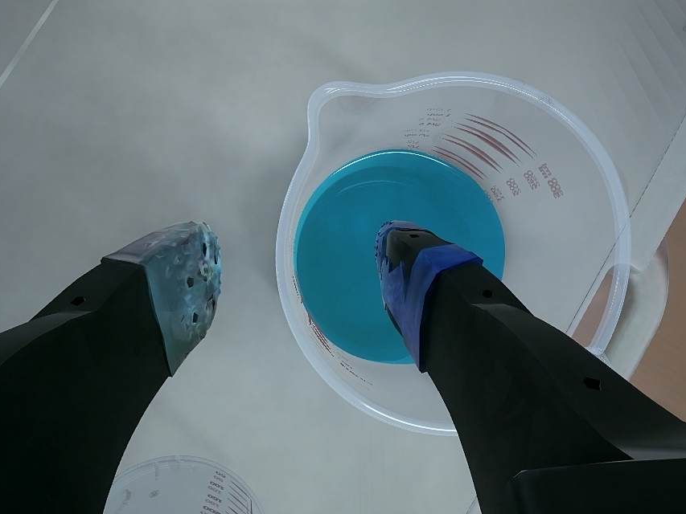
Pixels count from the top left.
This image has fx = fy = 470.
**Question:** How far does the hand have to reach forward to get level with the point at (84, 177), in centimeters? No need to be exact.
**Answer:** 6 centimeters.

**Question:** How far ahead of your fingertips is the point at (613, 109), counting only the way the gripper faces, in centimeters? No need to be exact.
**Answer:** 10 centimeters.

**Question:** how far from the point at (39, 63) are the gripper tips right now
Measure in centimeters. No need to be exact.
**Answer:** 14 centimeters.

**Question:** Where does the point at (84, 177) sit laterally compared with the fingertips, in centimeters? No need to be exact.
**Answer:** Left by 9 centimeters.

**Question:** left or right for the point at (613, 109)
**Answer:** Right.

